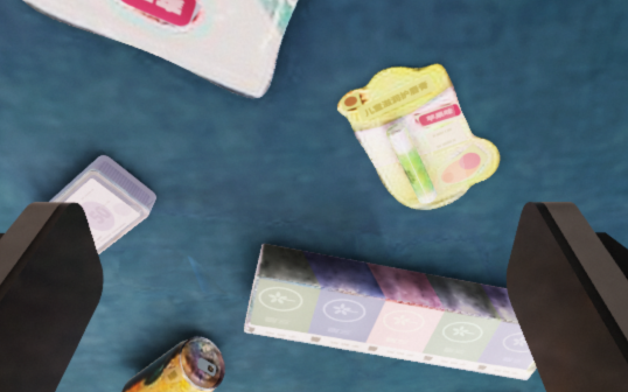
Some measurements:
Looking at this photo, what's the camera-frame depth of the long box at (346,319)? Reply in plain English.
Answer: In camera coordinates, the long box at (346,319) has a depth of 0.469 meters.
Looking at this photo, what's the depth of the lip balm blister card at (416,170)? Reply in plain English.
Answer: In camera coordinates, the lip balm blister card at (416,170) has a depth of 0.399 meters.
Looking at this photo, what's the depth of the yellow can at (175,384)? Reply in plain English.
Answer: In camera coordinates, the yellow can at (175,384) has a depth of 0.515 meters.
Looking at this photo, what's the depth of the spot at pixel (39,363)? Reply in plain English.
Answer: In camera coordinates, the spot at pixel (39,363) has a depth of 0.079 meters.
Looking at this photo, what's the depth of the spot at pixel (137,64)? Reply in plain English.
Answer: In camera coordinates, the spot at pixel (137,64) has a depth of 0.377 meters.
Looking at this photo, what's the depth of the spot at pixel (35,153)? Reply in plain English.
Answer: In camera coordinates, the spot at pixel (35,153) has a depth of 0.427 meters.
